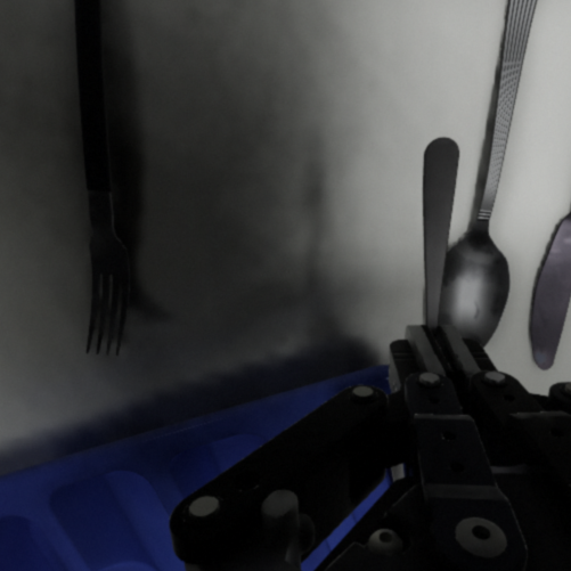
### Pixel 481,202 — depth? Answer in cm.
22.8 cm

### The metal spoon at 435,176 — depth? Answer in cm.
14.3 cm

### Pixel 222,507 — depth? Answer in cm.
8.1 cm

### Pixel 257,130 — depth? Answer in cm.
23.6 cm

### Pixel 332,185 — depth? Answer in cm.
24.0 cm

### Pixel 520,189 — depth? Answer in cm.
23.2 cm

